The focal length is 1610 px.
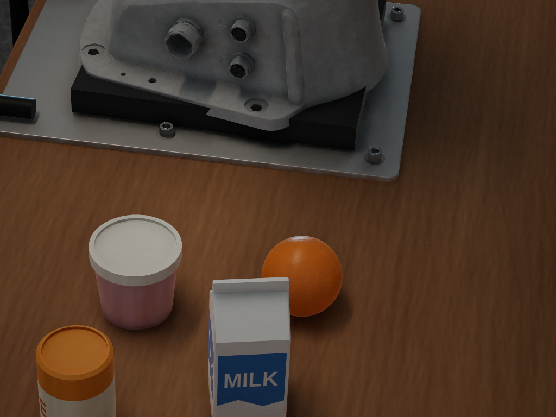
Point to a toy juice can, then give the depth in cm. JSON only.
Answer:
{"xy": [60, 355], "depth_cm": 87.4}

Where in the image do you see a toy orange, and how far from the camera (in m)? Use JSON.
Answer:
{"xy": [316, 259], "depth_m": 0.973}

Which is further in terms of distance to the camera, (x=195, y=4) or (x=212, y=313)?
(x=195, y=4)

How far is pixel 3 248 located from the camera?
103.8cm

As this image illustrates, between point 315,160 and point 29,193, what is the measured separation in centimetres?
19.7

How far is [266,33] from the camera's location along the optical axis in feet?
3.58

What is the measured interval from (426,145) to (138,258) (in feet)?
0.88

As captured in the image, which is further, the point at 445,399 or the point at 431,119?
the point at 431,119

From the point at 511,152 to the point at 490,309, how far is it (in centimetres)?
16.3

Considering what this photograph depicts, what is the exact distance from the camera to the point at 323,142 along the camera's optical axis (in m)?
1.12

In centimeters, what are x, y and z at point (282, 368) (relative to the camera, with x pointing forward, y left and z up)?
(89.6, -0.3, -8.9)

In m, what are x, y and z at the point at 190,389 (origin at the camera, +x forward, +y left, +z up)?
(0.949, 0.051, -0.107)

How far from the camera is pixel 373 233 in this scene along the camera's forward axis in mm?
1063

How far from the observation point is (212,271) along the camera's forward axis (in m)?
1.03

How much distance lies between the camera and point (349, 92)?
3.725 ft

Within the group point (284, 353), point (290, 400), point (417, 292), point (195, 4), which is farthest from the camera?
point (195, 4)

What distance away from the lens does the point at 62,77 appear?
3.856 ft

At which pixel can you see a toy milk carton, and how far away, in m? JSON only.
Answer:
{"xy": [237, 368], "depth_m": 0.892}

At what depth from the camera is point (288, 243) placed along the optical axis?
0.98 metres

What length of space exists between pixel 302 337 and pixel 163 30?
0.858 feet
